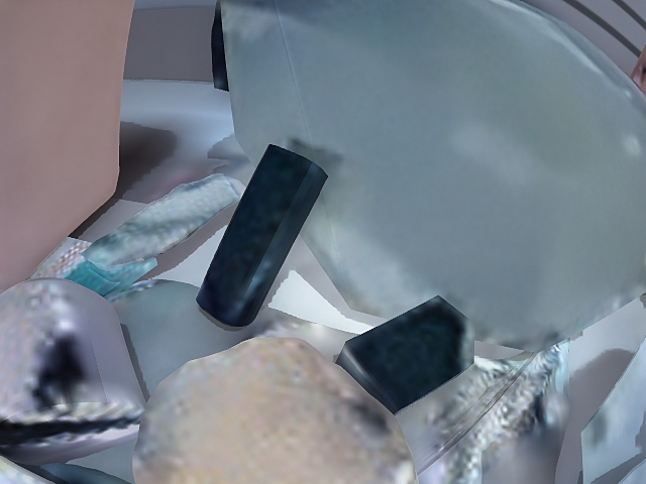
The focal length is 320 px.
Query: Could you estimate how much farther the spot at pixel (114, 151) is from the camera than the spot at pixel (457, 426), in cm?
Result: 4.0 centimetres
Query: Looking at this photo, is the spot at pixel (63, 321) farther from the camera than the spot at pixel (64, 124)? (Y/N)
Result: N
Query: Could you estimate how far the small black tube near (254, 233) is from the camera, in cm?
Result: 8.5 centimetres
